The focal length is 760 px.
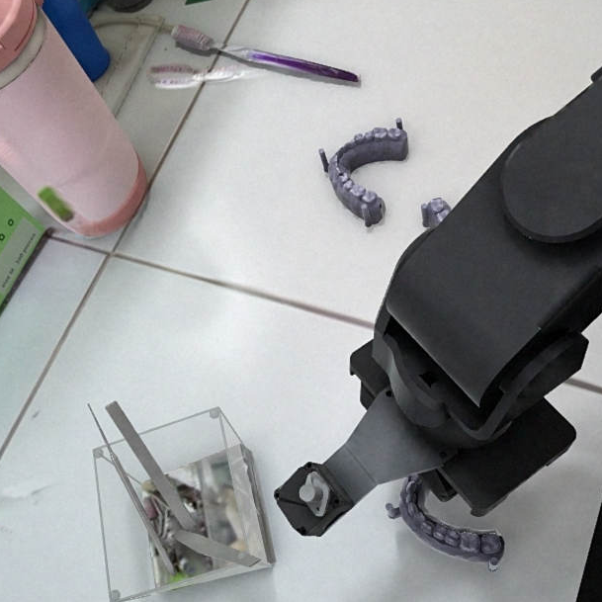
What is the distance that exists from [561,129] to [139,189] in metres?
0.43

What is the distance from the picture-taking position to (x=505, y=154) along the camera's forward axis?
0.29 m

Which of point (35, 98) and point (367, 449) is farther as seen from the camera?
point (35, 98)

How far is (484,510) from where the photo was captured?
358 mm

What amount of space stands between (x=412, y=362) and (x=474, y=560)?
16.7 centimetres

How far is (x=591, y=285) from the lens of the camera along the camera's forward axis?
0.911ft

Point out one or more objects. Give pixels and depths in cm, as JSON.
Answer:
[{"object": "pink tumbler", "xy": [47, 118], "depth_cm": 51.4}, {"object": "gray dental mold", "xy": [461, 546], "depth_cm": 43.3}]

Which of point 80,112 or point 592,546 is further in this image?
point 592,546

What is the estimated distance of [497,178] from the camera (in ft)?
0.96

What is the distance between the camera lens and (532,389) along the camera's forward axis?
301 millimetres

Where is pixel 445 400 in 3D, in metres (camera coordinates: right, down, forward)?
(0.062, 0.043, 0.331)

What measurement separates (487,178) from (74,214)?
1.309 ft

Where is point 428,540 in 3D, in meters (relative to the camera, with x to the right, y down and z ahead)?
(0.074, 0.139, 0.445)

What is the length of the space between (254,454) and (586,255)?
1.035 feet

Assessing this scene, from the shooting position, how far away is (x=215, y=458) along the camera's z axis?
50.9 centimetres

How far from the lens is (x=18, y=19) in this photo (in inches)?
18.26

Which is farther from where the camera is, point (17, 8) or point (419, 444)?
point (17, 8)

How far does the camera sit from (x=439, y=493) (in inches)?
15.22
